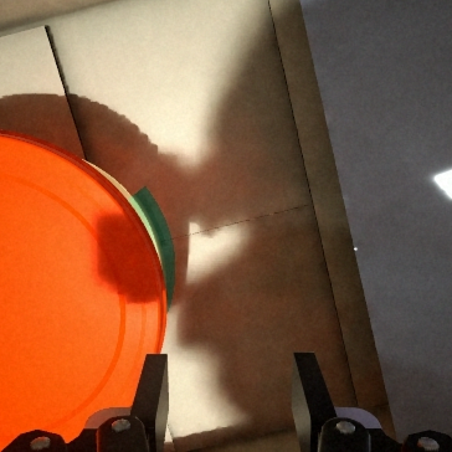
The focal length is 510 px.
<question>fingers -> point (246, 56): lateral, vertical, depth? Tell me briefly.</question>
<answer>Move 1.1 centimeters to the right, 11.6 centimeters up and 13.6 centimeters forward.</answer>
<question>distance gripper fingertips→point (219, 153)? Tell me briefly.</question>
<answer>Around 14.7 centimeters, I'd say.</answer>
